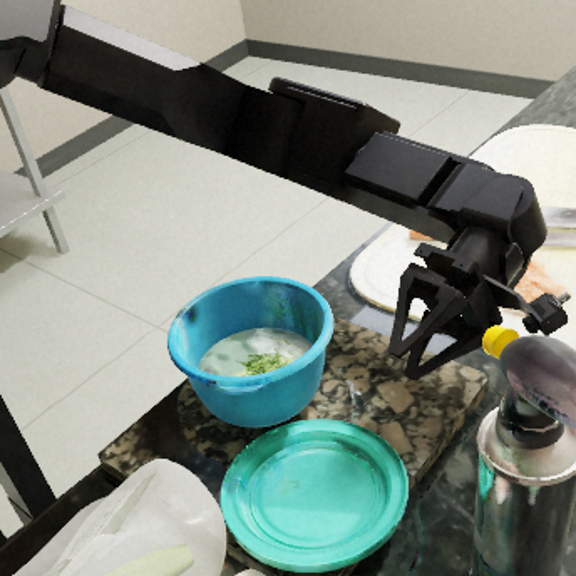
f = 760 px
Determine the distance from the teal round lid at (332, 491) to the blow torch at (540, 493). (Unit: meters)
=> 0.236 metres
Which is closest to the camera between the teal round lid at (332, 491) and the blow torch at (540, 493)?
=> the blow torch
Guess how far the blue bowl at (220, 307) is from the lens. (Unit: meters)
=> 0.841 metres
